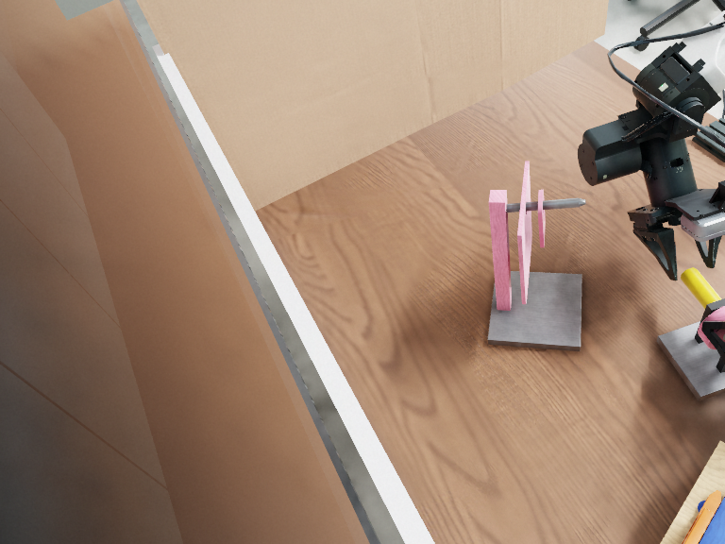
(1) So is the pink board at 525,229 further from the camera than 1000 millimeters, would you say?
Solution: No
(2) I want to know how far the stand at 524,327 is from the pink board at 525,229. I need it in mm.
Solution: 199 millimeters
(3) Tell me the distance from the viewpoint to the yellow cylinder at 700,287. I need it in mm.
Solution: 814 millimeters
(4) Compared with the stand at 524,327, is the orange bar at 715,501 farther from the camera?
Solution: No
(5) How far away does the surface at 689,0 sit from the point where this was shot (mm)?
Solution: 2356 millimeters
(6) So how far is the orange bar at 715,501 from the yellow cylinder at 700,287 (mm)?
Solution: 278 millimeters
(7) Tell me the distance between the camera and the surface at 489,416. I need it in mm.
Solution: 866 millimeters
